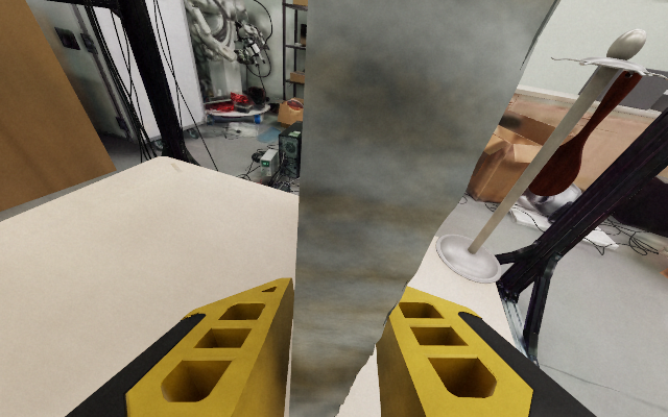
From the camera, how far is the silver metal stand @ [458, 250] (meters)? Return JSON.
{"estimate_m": 0.535}
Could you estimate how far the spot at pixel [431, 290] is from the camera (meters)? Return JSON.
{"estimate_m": 0.460}
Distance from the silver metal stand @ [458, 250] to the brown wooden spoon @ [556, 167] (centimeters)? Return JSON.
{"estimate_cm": 24.1}
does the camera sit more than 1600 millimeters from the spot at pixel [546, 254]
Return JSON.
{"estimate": false}
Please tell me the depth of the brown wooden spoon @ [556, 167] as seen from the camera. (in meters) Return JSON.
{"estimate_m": 0.414}
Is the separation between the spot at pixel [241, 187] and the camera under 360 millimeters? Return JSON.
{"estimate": false}
